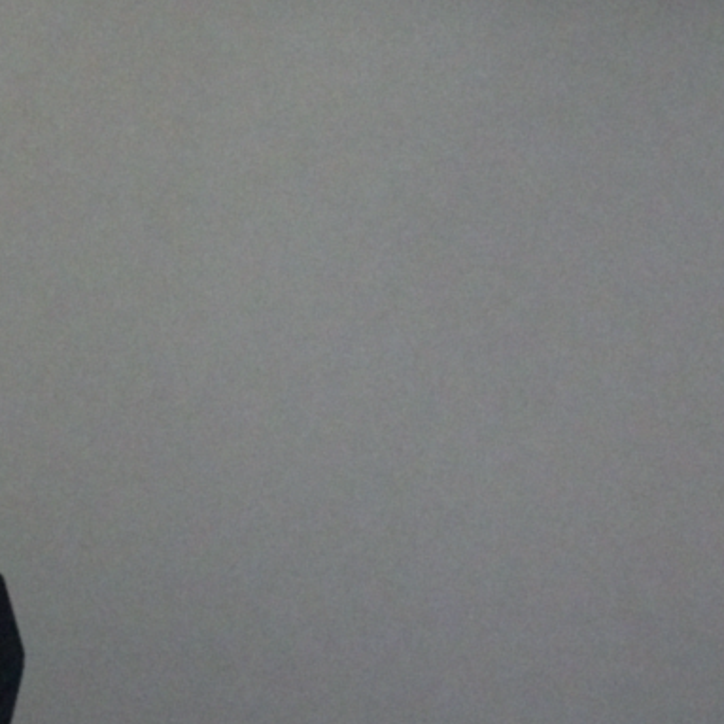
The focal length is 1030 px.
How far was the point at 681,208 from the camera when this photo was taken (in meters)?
0.333

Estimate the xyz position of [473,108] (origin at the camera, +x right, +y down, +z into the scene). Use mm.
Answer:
(37, -84, 341)

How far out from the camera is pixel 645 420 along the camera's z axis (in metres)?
0.307

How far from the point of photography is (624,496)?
0.299 m

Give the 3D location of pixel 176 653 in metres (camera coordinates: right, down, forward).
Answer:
(-0.049, 0.078, 0.277)

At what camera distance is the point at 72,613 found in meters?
0.279

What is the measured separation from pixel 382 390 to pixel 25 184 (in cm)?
12.8

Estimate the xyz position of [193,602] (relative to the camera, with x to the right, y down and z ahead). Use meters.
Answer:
(-0.046, 0.065, 0.282)

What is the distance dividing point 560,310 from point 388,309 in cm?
5.3

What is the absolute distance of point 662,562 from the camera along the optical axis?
293 millimetres

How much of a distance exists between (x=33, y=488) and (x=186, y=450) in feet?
0.141

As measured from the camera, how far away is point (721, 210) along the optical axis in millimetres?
333

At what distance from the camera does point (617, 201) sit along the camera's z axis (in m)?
0.332

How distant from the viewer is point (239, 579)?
11.21 inches

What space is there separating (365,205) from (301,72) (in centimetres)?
5.3

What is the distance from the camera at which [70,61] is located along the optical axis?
0.337 meters
